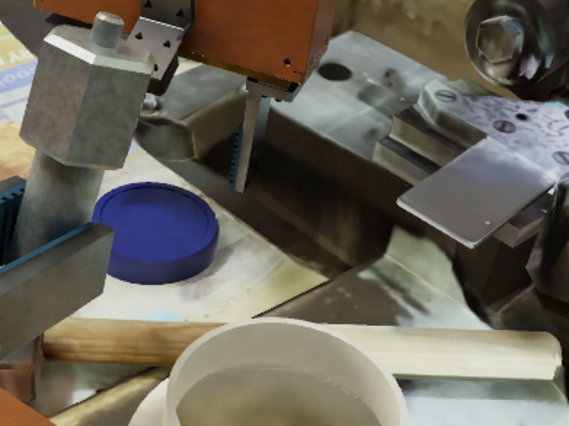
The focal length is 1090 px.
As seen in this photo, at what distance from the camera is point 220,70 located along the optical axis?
82.8 centimetres

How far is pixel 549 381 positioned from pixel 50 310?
0.363 m

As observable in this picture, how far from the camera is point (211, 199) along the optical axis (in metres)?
0.728

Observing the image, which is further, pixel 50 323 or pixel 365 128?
pixel 365 128

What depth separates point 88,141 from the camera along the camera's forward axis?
0.295 metres

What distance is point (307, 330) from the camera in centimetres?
36.4

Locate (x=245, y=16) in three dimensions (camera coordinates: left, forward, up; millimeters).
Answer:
(20, 556, 99)

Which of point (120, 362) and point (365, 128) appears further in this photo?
point (365, 128)

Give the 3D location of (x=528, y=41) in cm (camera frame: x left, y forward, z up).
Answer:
(-13.6, 63.4, 9.6)

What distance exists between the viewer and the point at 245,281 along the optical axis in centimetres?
66.0

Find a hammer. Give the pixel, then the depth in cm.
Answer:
(466, 356), 57.9 cm

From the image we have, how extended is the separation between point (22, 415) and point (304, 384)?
7.56 inches

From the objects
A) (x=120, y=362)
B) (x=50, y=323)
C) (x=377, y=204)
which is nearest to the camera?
(x=50, y=323)

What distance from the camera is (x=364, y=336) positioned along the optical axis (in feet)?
1.889

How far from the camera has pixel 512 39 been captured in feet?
2.067

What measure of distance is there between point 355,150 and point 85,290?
1.216ft

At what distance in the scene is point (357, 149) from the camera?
0.665m

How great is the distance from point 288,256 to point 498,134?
0.149 metres
